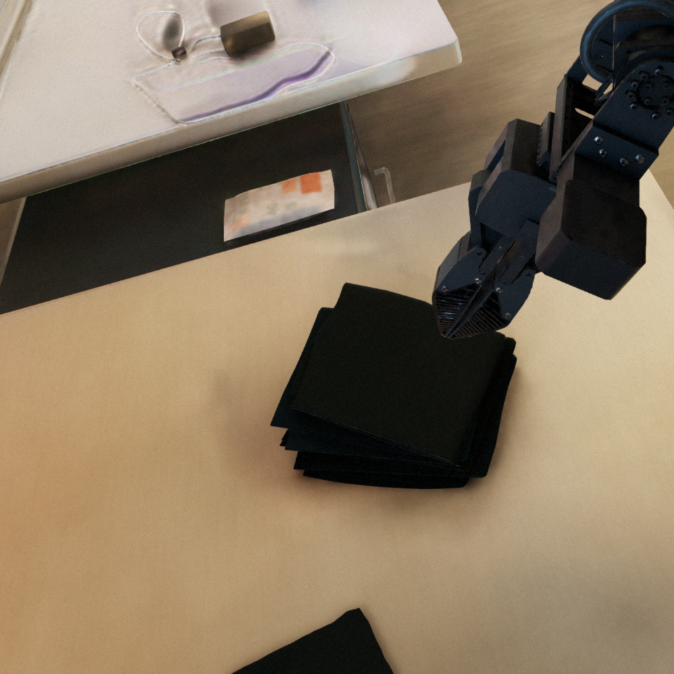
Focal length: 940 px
Of the folded towel at (415, 400) and the spot at (439, 197), the more distant from the viewpoint is the spot at (439, 197).
In this photo, of the brown block at (240, 31) and the spot at (663, 205), the one closer to the camera is the spot at (663, 205).
Measured in 3D, the distance from the spot at (663, 205) to the brown block at (240, 31) is 0.78 m.
From the camera's viewpoint, the farther of the spot at (164, 364) and the spot at (288, 145) is the spot at (288, 145).
Along the camera's viewing axis, the spot at (91, 638) is 0.78 m out.
